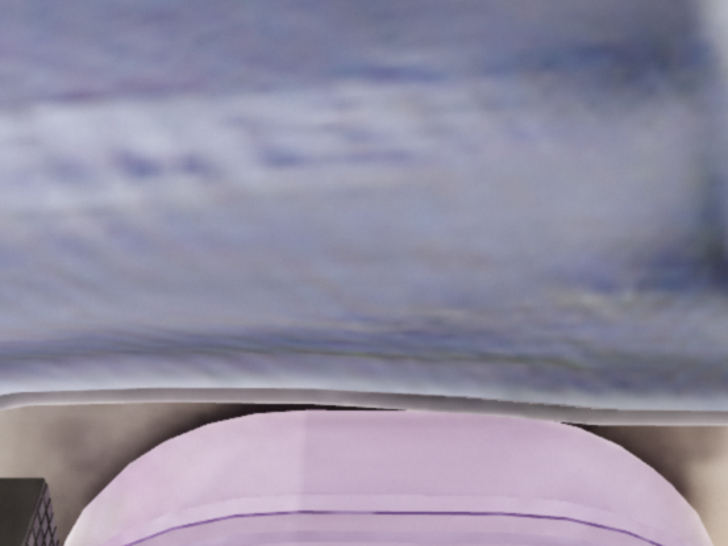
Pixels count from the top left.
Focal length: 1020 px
Operator: The spot at pixel 149,149 closer than 3.1 centimeters to the lens? Write 1 for yes and 0 for no.
Robot: 0
Operator: Give me the range from the camera to the spot at pixel 554,23. Answer in centimetres.
Robot: 6.1 centimeters
Operator: distance from camera to the spot at pixel 234,451? Answer in centimetres.
Robot: 10.5 centimeters
Operator: I wonder if the spot at pixel 315,528 is further away from the camera than the spot at pixel 404,220. Write 1 for yes and 0 for no.
Robot: 1
